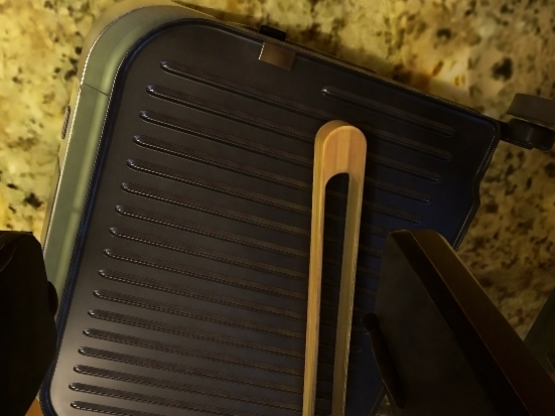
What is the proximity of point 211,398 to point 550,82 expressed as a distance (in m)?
0.345

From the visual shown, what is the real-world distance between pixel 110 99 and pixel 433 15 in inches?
9.47

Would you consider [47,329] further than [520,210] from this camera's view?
No

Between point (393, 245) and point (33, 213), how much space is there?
1.168 ft

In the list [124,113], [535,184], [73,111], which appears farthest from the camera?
[535,184]

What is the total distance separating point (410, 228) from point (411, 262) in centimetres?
26.7

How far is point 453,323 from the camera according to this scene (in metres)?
0.050

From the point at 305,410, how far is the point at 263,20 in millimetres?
273

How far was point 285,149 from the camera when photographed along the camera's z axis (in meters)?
0.285

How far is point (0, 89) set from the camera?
0.328 metres

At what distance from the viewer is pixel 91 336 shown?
303mm

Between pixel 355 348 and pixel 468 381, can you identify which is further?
pixel 355 348

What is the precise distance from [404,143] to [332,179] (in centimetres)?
4.7

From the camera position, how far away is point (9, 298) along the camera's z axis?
0.193ft

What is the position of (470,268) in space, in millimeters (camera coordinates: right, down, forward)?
(166, 52, 437)

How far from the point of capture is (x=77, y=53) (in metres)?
0.329

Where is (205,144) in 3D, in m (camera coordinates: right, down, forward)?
(-0.041, -0.036, 0.275)

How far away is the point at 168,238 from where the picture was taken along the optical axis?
0.290 meters

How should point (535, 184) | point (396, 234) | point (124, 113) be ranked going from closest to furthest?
point (396, 234) → point (124, 113) → point (535, 184)

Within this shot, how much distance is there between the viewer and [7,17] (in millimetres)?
315

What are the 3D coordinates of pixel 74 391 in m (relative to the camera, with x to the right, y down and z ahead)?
(-0.134, 0.121, 0.314)

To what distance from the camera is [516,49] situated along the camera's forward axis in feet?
1.241

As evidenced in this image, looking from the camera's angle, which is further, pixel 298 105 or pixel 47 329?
pixel 298 105
